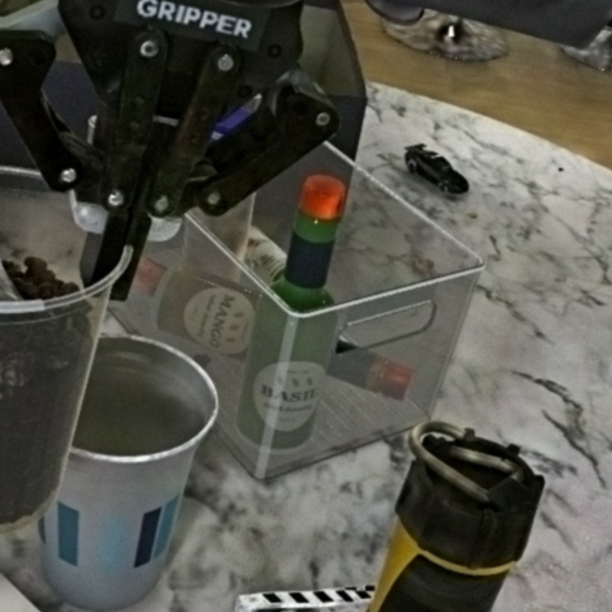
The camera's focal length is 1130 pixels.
Query: what depth is the spot at pixel (34, 289) at
Result: approx. 43.1 centimeters
Query: Answer this for the image: the black yellow torch at (463, 517) closer to the camera than the spot at pixel (604, 512)? Yes or no?
Result: yes
Query: depth from camera for the clear cup at (5, 285)
Result: approx. 37.3 centimeters
Query: For the log: distance between the clear cup at (5, 285) and the spot at pixel (530, 371)?
Result: approx. 54.0 centimeters
